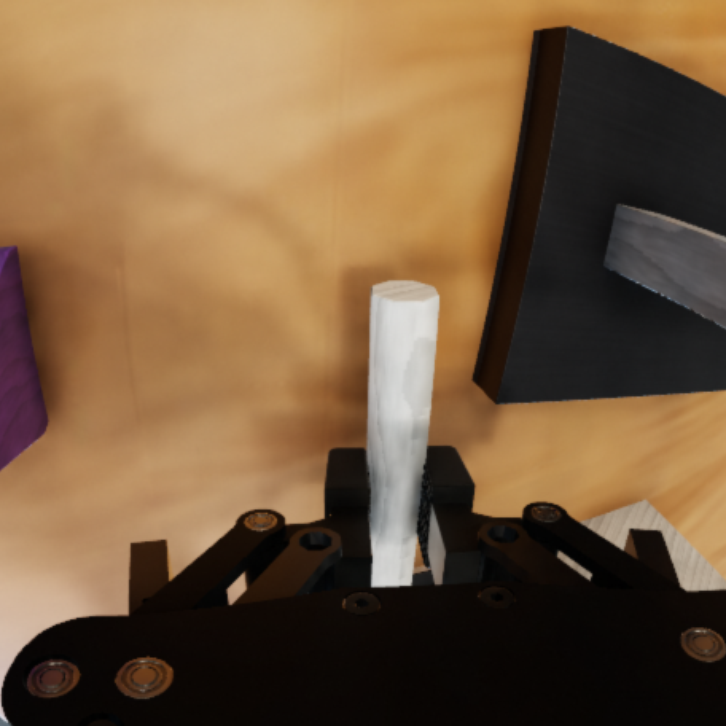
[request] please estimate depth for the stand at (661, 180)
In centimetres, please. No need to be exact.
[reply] 10 cm
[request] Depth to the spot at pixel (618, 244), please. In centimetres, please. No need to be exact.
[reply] 10 cm
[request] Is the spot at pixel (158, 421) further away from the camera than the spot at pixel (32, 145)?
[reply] Yes
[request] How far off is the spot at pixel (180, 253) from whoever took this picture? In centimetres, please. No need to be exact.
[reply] 10 cm
